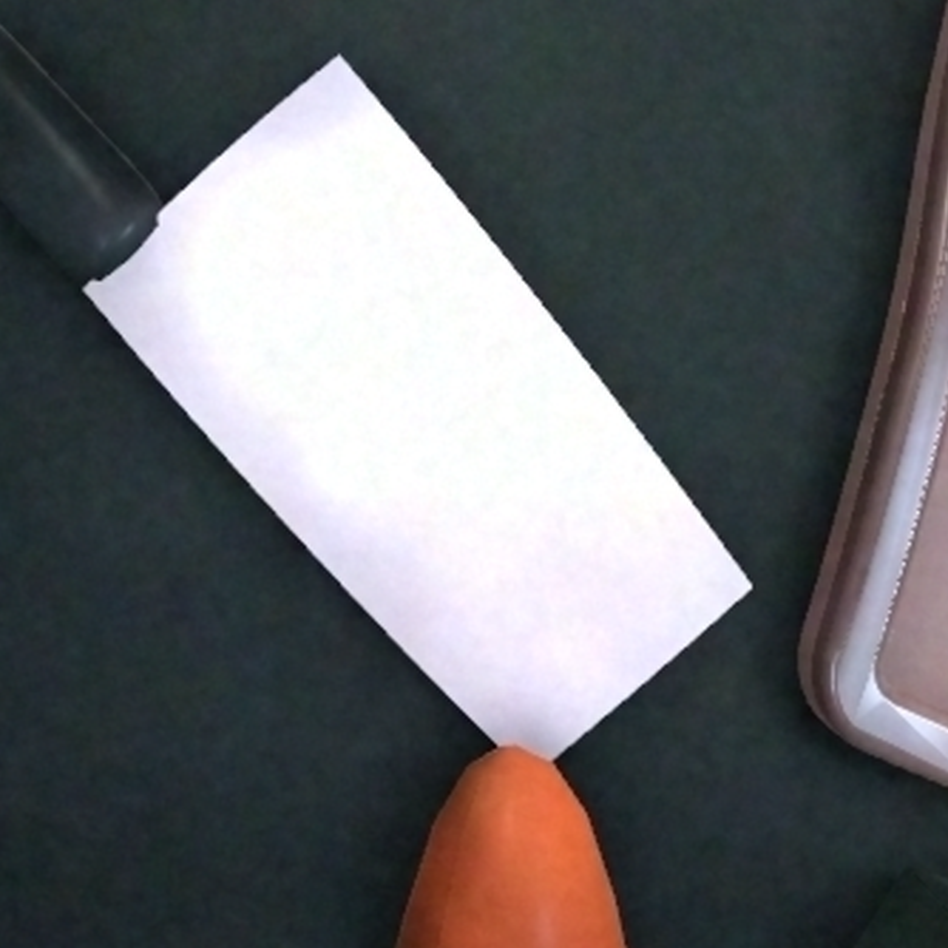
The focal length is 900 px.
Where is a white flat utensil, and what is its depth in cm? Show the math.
Pixel: (373, 432)
Edges: (204, 431), (462, 205)
Size in the image = sqrt((462 - 204)**2 + (431 - 205)**2) = 343 px
Physical size ~ 5.1 cm
Depth = focal length * physical size / size in the image = 900 * 5.1 / 343 = 13.4 cm
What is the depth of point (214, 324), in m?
0.125
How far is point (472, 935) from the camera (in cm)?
11.3
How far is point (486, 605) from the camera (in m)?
0.133
